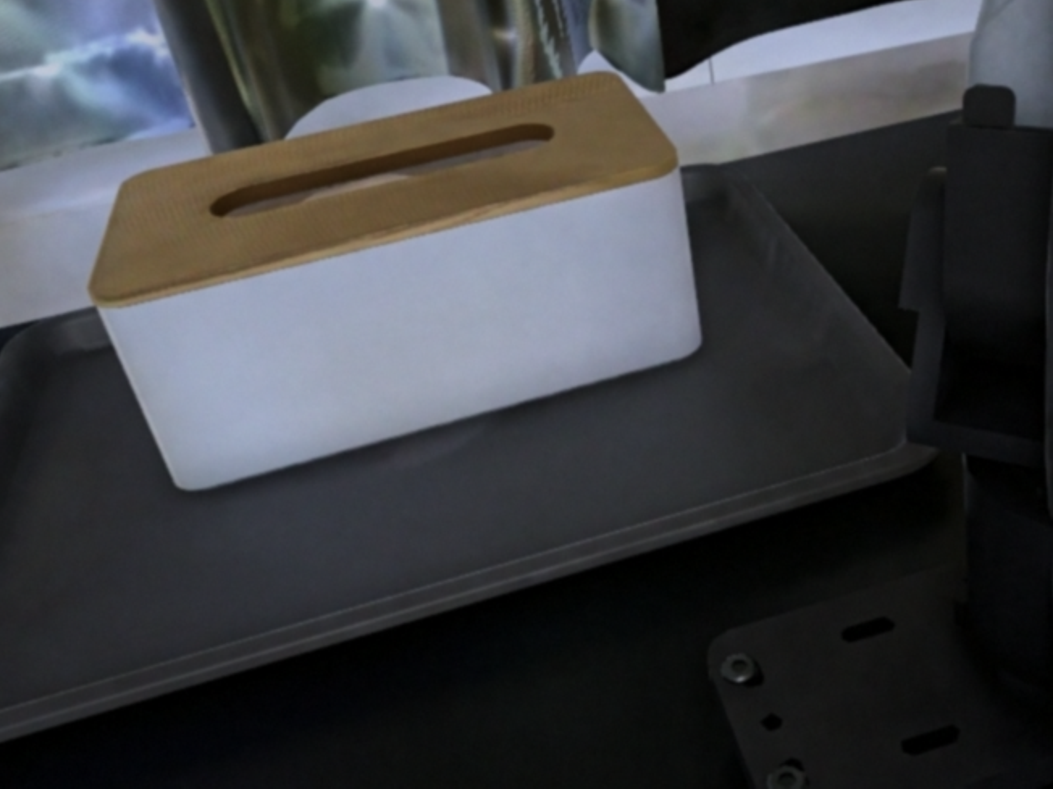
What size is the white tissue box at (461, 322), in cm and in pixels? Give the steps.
Actual size ≈ 21.4 cm
Edge pixels: (139, 401), (692, 266)
Size in pixels = √((692 − 139)² + (401 − 266)²) = 569 px
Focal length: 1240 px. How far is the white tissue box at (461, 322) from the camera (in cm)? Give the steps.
Depth = focal length × actual size ÷ size in pixels = 1240 × 21.4 ÷ 569 = 46.6 cm
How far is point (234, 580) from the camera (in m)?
0.43
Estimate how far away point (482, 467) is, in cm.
47.3
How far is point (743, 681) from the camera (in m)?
0.33
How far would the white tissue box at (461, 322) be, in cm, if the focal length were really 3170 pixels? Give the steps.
Depth = focal length × actual size ÷ size in pixels = 3170 × 21.4 ÷ 569 = 119.2 cm
